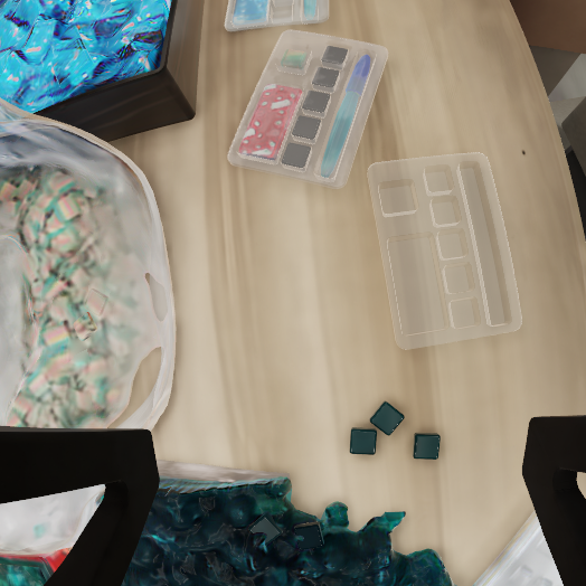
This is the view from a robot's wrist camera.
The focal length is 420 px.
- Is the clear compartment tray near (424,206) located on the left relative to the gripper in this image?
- no
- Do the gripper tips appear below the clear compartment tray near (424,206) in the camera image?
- Yes.
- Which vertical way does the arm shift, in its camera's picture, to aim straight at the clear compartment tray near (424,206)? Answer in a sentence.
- Per the wrist feed, pointing the jaws at the clear compartment tray near (424,206) needs a move up.
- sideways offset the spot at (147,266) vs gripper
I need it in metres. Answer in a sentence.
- In the left-right direction, the spot at (147,266) is displaced from the claw by 0.170 m left.
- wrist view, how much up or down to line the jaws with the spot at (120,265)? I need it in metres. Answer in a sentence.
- In the wrist view, the vertical jog that puts the tool tip in line with the spot at (120,265) is 0.039 m up.
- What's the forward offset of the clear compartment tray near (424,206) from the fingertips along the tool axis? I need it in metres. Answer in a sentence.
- For the fingertips to be even with the clear compartment tray near (424,206), the arm must advance 0.248 m.
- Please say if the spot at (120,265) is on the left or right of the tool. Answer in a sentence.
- To reach the spot at (120,265), the hand has to go left.
